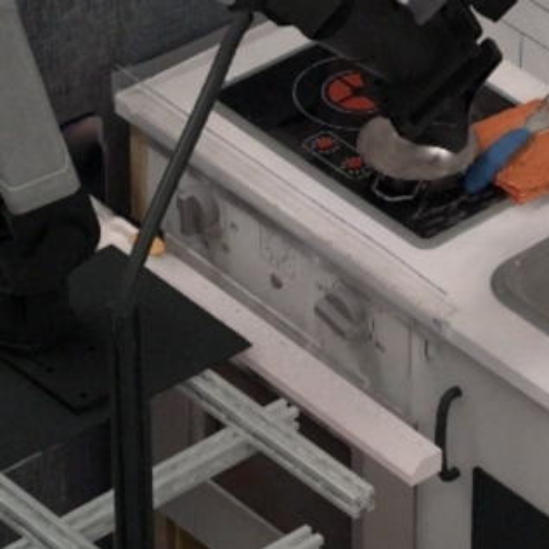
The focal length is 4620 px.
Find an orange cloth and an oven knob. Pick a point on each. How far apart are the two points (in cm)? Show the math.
Orange cloth: at (544, 156), depth ≈ 371.9 cm
Oven knob: at (350, 310), depth ≈ 364.8 cm
Offset across the image ≈ 19.6 cm
Depth offset = 371.9 − 364.8 = 7.1 cm
Straight-line distance = √(offset across the image² + depth offset²) = √(19.6² + 7.1²) = 20.8 cm
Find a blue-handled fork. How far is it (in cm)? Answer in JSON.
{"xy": [497, 151], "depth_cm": 370.3}
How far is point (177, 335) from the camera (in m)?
3.526
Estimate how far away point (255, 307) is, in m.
3.770
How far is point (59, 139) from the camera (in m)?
3.389
